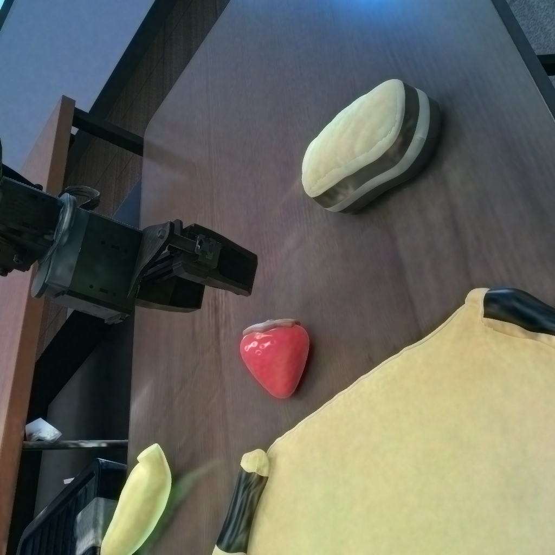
Query: Less than 32 cm from the camera: is that where the red strawberry @ (283, 370) is?
Result: No.
Query: Estimate the camera's range to the yellow banana @ (137, 524).
Result: ~53.7 cm.
Query: Between the spot at (450, 536) and the toy cake slice @ (349, 174), how much farther out is the latter?
Result: ~11.2 cm.
Query: Range to the spot at (244, 414)?
Result: ~50.1 cm.
Query: What's the z-distance of the spot at (260, 458) from the camera?
Result: ~44.7 cm.
Query: Which is nearer in depth, the spot at (505, 373) or the spot at (451, 58)?
Result: The spot at (505, 373).
Query: Where along the depth axis is the spot at (512, 52), counting from the camera?
Result: ~39.2 cm.
Query: Looking at this photo, what's the depth of the spot at (263, 276)?
Result: ~54.4 cm.
